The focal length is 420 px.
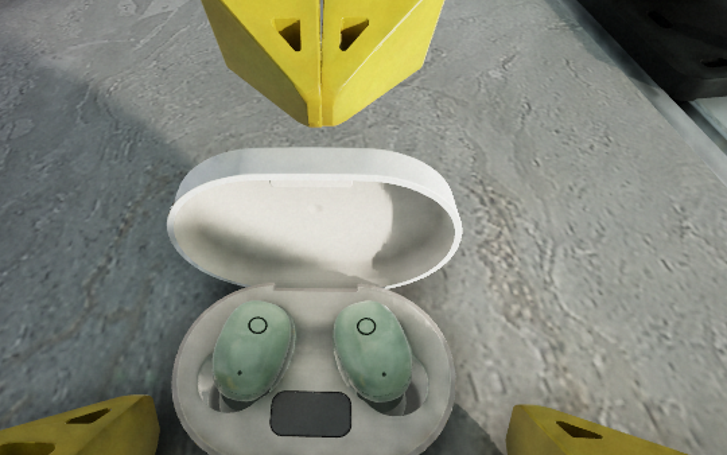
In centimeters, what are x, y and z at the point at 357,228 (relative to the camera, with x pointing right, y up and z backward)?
(-0.2, 0.0, -9.8)

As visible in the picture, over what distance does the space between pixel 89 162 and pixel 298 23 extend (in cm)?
10.7

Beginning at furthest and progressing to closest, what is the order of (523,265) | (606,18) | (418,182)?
(606,18)
(523,265)
(418,182)

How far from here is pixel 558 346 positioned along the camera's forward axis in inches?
4.44

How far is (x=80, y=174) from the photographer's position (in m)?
0.139

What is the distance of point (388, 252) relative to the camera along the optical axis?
4.06 inches

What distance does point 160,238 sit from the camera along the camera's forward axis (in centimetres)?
12.4

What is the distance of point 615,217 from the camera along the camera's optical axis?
14.2 centimetres

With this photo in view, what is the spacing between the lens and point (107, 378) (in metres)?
0.097

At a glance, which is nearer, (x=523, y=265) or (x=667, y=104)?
(x=523, y=265)

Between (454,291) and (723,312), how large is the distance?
0.071 metres

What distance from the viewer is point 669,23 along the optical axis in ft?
0.673

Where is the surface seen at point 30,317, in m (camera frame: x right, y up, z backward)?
(-0.092, -0.025, -0.105)

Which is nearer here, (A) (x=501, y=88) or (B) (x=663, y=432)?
(B) (x=663, y=432)

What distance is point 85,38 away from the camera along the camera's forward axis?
192mm

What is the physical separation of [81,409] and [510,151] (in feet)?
0.491

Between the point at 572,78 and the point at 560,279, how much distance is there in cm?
10.4
